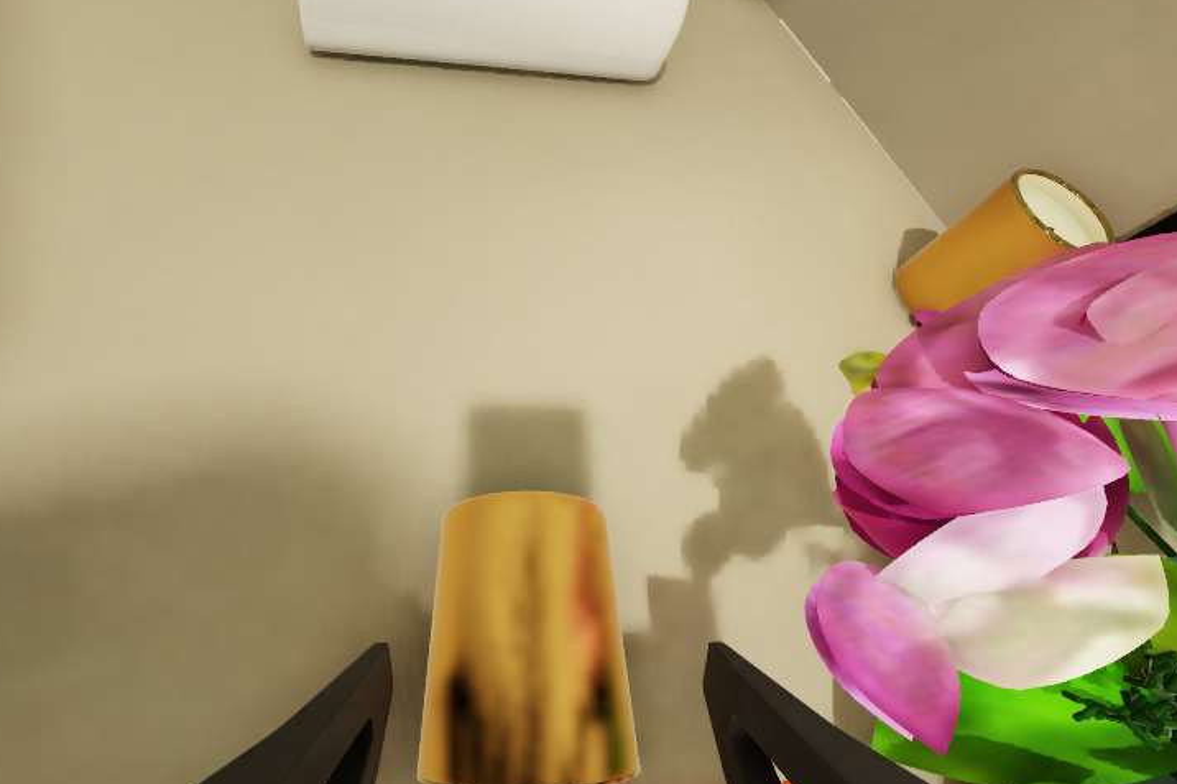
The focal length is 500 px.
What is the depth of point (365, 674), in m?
0.10
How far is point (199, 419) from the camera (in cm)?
15.8
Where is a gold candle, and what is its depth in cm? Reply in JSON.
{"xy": [512, 572], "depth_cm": 11.5}
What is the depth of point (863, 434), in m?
0.09
